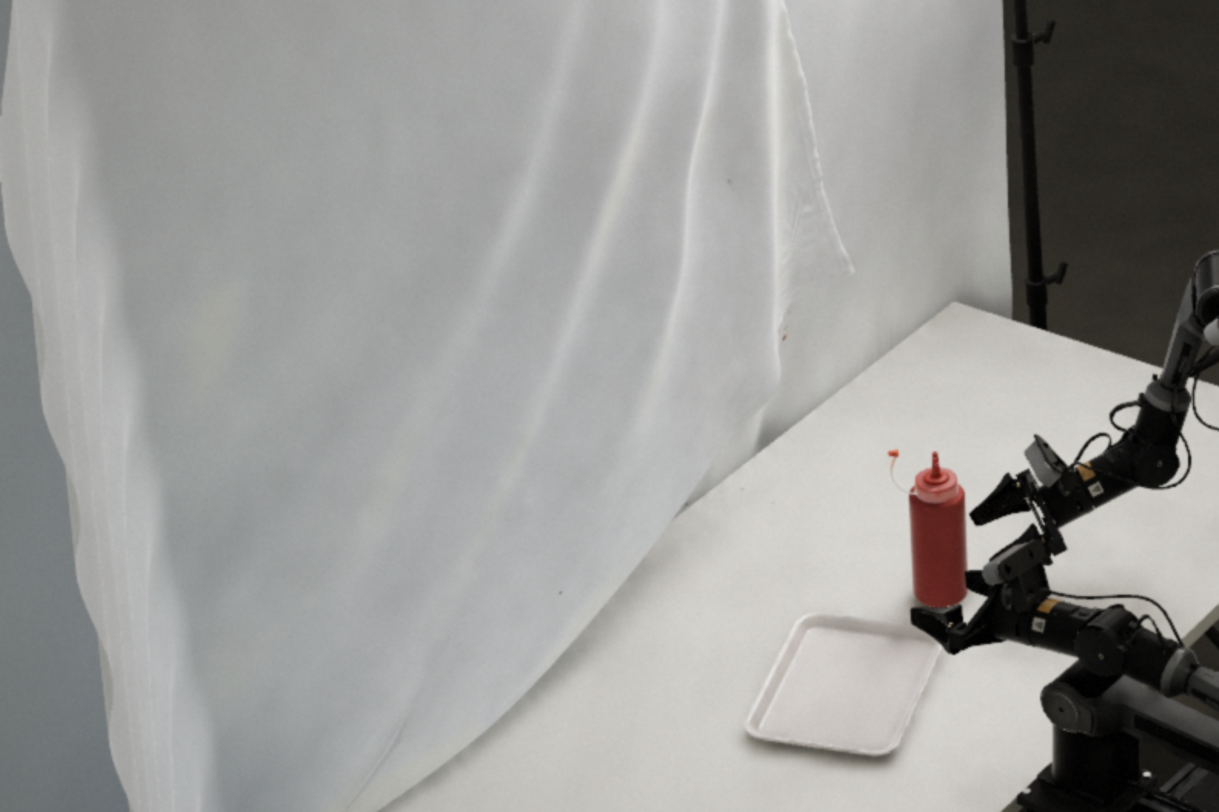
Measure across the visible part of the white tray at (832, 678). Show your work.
True span ≈ 19.3 cm
Edge pixels: (769, 672), (922, 694)
Span in the image = sqrt((922 - 769)^2 + (694 - 672)^2) = 155 px
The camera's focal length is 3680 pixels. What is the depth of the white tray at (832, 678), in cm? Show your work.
Depth = focal length * true span / span in the image = 3680 * 19.3 / 155 = 458.2 cm
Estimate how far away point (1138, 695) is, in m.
4.079
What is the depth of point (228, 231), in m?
3.892
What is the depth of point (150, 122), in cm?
375.9
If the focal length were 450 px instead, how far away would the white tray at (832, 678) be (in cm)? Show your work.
Depth = focal length * true span / span in the image = 450 * 19.3 / 155 = 56.0 cm
